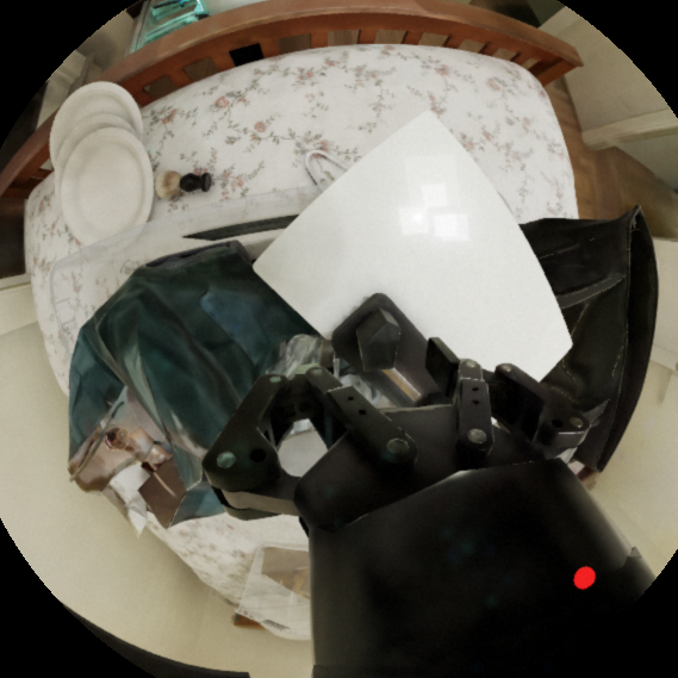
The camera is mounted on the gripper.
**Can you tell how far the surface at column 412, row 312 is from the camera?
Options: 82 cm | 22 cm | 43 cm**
22 cm

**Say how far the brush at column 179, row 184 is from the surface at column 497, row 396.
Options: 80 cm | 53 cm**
53 cm

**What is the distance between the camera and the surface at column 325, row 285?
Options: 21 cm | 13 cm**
21 cm

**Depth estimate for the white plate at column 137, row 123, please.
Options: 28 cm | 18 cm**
28 cm

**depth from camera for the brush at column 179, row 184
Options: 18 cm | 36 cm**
36 cm

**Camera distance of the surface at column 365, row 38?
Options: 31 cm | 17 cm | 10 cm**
31 cm

